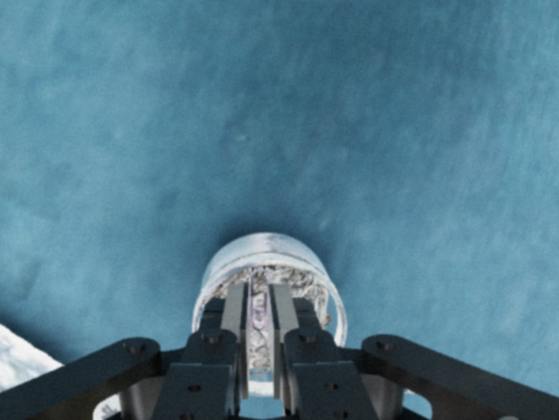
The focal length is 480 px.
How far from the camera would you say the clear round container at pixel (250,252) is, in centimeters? 17.7
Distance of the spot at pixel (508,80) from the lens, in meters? 0.199
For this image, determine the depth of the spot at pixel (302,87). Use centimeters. 19.3
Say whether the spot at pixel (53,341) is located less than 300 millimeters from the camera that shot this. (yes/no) Yes
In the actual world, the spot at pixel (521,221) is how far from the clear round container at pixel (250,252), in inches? 5.3
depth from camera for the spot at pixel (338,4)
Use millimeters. 187
